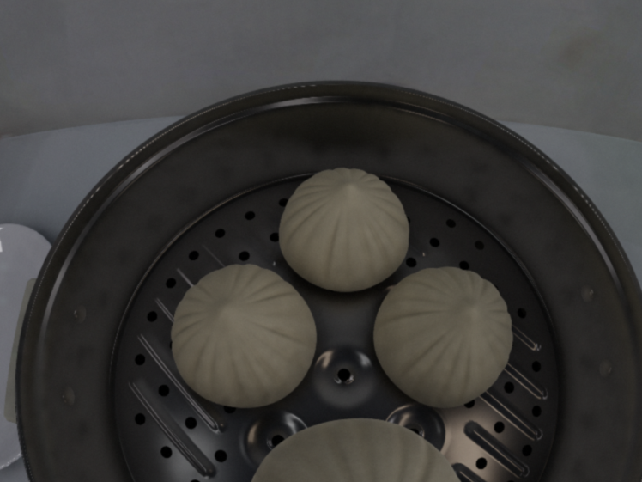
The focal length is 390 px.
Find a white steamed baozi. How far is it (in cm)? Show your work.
Position in the image: (317, 241)
Opposite edges: (278, 229), (409, 229)
Size in the image = 409 − 278 = 131 px
Actual size ≈ 7.4 cm
Distance from the camera = focal length × actual size ÷ size in the image = 390 × 7.4 ÷ 131 = 22.0 cm
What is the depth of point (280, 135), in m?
0.235
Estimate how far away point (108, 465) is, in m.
0.163
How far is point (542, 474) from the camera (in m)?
0.169
